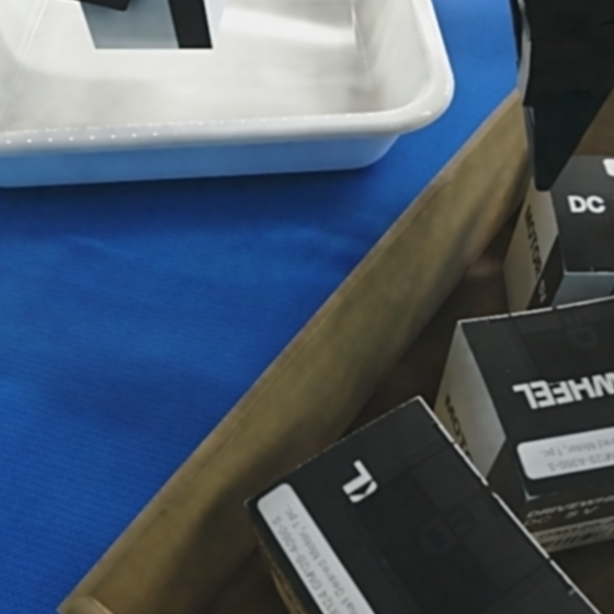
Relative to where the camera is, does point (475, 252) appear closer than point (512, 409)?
No

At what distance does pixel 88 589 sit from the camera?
117 mm

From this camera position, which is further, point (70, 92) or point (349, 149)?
point (70, 92)

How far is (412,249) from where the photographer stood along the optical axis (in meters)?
0.179

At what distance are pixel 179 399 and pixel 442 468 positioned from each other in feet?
0.350

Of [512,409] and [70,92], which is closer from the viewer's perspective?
[512,409]

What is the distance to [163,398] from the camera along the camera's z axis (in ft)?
0.718

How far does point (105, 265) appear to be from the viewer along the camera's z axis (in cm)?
25.5

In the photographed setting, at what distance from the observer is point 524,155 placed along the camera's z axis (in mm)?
231

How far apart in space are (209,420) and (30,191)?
0.141m

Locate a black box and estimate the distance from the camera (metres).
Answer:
(379, 555), 0.129 metres

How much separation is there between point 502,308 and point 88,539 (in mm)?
156

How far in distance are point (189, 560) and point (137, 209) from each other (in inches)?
6.48

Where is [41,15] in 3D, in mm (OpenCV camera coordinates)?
(-146, -159, 358)

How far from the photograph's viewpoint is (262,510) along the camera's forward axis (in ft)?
0.448

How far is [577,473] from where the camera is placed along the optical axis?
0.455ft

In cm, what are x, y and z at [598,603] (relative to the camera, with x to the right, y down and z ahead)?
(7.8, 8.0, 17.3)

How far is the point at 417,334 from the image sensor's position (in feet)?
0.737
